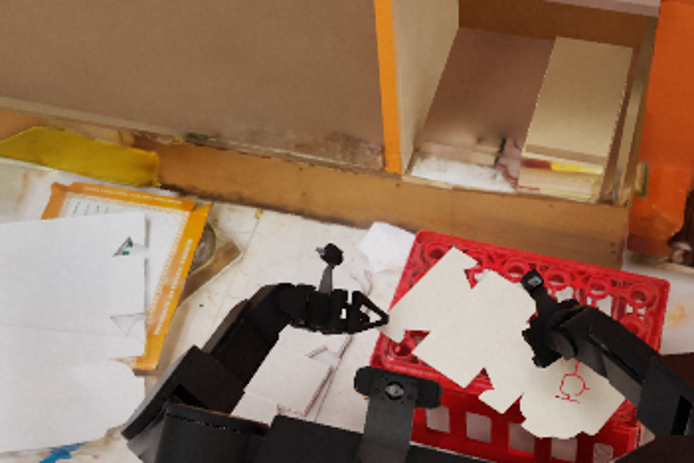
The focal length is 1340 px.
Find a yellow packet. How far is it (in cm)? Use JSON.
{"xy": [109, 161], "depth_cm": 262.8}
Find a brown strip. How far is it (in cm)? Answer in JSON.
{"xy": [210, 272], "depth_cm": 252.1}
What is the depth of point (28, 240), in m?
2.531
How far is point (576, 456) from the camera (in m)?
2.151
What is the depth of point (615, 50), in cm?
242.5
